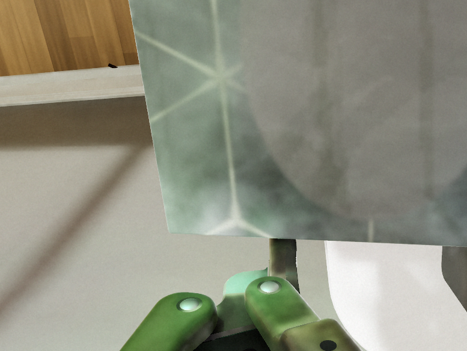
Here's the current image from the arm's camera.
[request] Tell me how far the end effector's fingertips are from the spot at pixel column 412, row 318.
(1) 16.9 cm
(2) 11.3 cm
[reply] 1
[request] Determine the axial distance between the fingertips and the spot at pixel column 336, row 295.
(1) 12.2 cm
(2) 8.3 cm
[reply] 1
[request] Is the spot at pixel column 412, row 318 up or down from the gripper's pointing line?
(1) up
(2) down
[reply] 2
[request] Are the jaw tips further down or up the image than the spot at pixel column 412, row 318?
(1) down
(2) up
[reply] 2
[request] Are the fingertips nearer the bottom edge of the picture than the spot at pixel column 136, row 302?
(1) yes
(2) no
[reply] 2
